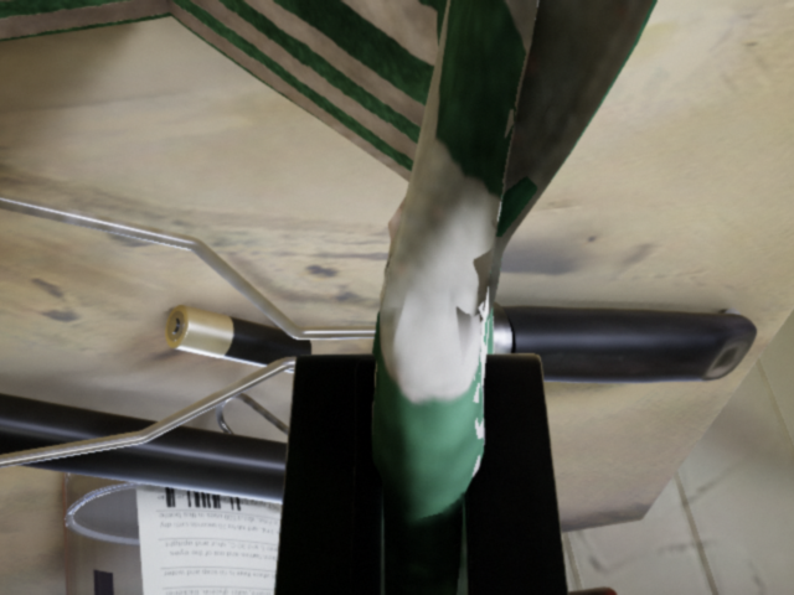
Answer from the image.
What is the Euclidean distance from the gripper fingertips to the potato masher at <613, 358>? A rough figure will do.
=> 30cm
